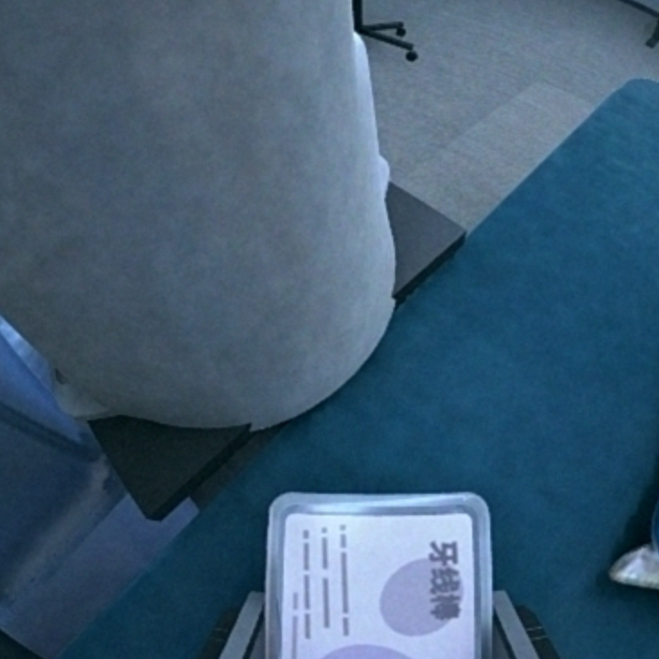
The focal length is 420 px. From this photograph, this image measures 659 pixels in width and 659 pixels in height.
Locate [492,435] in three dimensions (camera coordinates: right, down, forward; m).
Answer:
(0.057, 0.038, 0.136)

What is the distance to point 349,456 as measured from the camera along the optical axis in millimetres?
138

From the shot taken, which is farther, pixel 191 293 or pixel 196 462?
pixel 196 462

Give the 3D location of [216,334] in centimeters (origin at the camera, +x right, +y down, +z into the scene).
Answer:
(-2.9, 0.1, 10.6)

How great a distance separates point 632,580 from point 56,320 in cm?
18.7

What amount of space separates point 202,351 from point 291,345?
26mm

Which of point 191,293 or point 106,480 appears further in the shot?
point 106,480

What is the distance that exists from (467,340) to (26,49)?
0.519 feet

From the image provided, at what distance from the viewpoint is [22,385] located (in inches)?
9.13

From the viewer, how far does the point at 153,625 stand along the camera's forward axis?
112mm

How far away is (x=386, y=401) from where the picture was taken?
0.15 metres

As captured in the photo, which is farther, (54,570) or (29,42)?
(54,570)

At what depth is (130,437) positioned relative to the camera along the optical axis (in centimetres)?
13.9

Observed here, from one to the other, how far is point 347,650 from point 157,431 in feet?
0.32

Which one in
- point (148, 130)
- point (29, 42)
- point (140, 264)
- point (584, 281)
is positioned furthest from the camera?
point (584, 281)

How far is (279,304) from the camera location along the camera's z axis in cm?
10.8

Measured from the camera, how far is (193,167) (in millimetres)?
69

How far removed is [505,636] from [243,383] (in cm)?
10.0

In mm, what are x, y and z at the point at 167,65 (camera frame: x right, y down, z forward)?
(-26, -40, 52)

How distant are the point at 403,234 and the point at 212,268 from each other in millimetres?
105

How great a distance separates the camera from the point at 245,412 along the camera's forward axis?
0.13m

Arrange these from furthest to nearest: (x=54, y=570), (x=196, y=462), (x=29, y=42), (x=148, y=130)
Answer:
(x=54, y=570)
(x=196, y=462)
(x=148, y=130)
(x=29, y=42)

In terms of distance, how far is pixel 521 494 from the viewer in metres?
0.12
